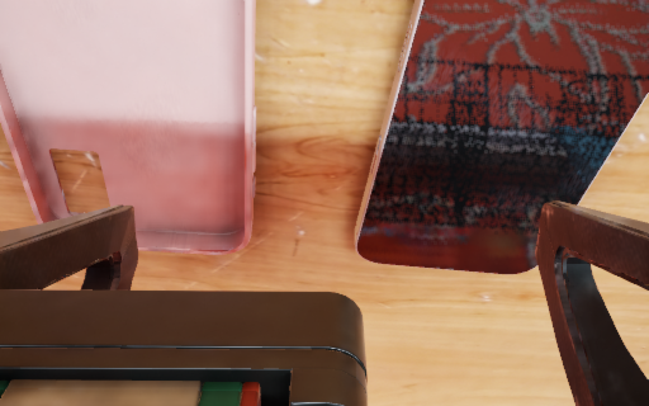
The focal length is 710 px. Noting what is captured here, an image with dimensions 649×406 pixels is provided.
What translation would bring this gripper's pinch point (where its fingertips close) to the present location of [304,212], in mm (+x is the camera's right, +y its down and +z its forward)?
(-10, -4, 99)

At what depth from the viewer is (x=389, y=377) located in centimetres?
36.2

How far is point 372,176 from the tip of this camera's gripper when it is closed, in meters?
0.076

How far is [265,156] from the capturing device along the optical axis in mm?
238

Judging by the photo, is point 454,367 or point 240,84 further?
point 454,367

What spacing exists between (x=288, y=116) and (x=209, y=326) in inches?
6.03

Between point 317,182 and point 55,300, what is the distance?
0.559 feet

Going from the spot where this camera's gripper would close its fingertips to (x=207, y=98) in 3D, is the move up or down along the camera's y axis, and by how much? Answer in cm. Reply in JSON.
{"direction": "up", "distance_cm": 3.9}

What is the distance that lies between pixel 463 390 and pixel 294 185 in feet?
0.593

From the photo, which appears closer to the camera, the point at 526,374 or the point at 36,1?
the point at 36,1

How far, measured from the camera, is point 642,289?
0.297m

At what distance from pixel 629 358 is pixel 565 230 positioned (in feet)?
0.090

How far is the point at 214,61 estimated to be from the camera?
20.4cm

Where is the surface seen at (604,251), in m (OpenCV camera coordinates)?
(0.050, 0.009, 0.127)

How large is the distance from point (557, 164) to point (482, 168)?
23 millimetres

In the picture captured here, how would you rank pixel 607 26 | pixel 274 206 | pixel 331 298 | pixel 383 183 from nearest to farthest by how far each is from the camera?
pixel 331 298, pixel 607 26, pixel 383 183, pixel 274 206

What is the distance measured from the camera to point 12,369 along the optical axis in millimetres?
70

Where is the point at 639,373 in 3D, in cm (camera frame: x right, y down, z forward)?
(6.0, 3.2, 13.6)

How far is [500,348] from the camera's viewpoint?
337 millimetres

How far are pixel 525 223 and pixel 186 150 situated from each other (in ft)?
0.391

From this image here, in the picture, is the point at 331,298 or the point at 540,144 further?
the point at 540,144

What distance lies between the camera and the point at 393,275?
29.1 centimetres

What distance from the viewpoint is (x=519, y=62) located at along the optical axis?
19.5 cm

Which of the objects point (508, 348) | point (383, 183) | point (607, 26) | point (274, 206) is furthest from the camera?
point (508, 348)

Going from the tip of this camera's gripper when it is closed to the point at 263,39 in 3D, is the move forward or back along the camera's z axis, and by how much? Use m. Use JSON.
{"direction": "forward", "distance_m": 0.040}

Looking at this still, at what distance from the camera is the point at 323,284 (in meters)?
0.297

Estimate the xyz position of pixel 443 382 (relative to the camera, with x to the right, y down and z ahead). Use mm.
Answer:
(61, 92, 365)
